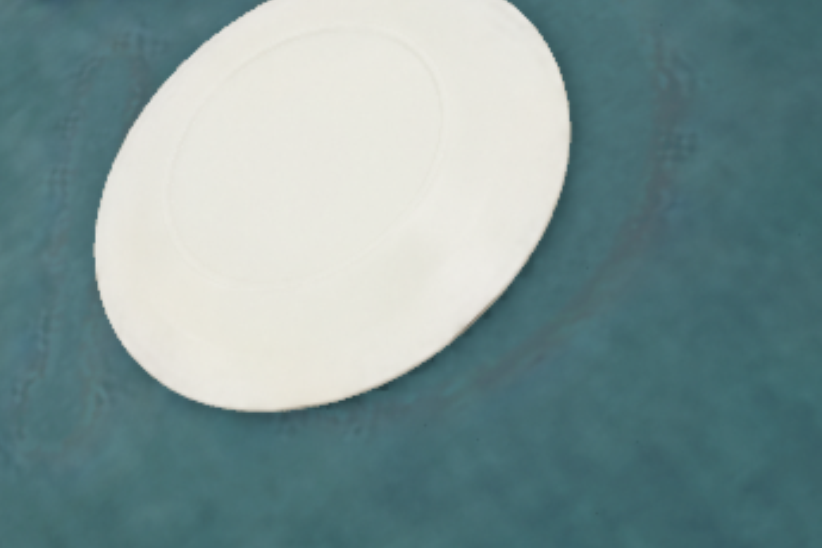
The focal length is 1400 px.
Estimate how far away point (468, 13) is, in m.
0.559
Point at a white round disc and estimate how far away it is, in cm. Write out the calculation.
Location: (401, 215)
Edge pixels: (148, 373), (514, 7)
Span in pixels = sqrt((514 - 148)^2 + (373 - 7)^2) = 518 px
True span: about 20.4 cm
Distance = focal length * true span / span in pixels = 1400 * 20.4 / 518 = 55.1 cm
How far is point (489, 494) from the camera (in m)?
0.468
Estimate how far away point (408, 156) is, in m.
0.525
